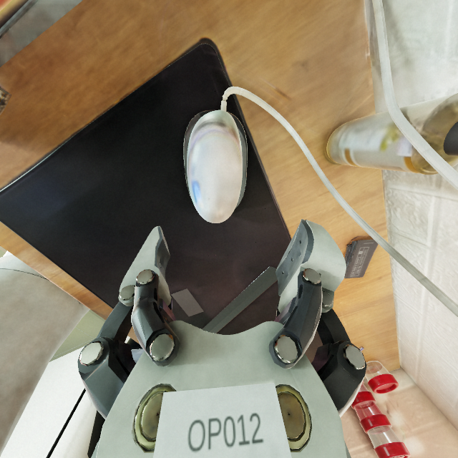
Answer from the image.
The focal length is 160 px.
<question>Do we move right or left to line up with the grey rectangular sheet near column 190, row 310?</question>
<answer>left</answer>
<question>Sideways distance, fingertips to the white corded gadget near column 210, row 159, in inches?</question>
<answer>left 0.5</answer>
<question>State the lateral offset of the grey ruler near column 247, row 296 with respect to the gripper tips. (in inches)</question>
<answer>right 1.6</answer>
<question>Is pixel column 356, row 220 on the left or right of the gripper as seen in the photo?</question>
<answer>right</answer>
